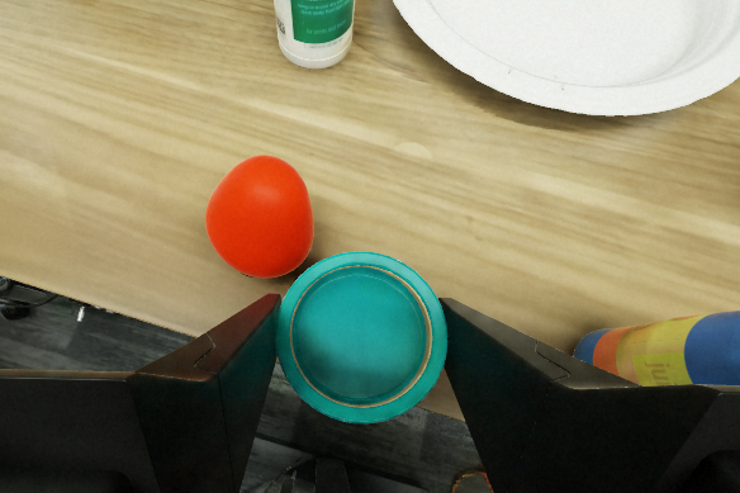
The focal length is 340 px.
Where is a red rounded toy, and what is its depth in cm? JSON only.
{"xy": [280, 224], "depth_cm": 12.3}
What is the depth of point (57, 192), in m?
0.172
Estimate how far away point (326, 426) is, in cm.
114.1
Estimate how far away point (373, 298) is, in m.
0.109
